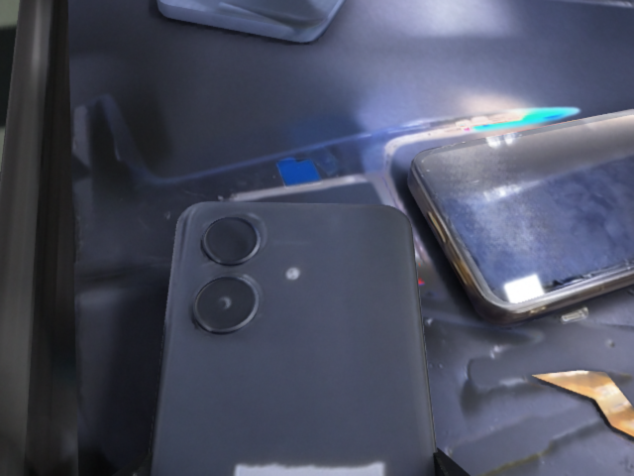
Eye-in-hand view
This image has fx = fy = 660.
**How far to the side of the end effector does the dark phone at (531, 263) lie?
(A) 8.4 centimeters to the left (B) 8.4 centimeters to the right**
(B)

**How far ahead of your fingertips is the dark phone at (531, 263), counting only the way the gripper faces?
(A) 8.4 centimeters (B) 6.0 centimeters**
(B)

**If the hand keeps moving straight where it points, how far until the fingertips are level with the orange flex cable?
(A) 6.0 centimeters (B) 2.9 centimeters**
(B)

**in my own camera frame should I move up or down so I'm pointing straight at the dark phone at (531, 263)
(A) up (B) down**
(A)

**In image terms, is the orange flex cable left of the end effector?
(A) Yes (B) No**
(B)

